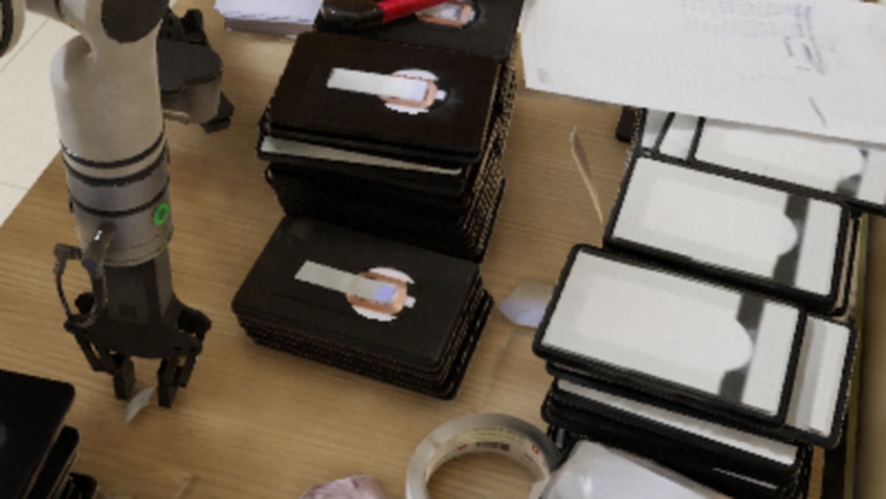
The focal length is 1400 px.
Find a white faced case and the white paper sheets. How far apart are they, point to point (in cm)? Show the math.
White faced case: at (810, 231), depth ≈ 93.1 cm
White paper sheets: at (731, 27), depth ≈ 112.0 cm
Offset in the image plane ≈ 14.7 cm
Depth offset = 112.0 − 93.1 = 18.9 cm
Total distance = √(offset in the image plane² + depth offset²) = √(14.7² + 18.9²) = 23.9 cm
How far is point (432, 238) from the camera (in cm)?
102.2
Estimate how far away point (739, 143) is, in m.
1.003
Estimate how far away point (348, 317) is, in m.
0.949
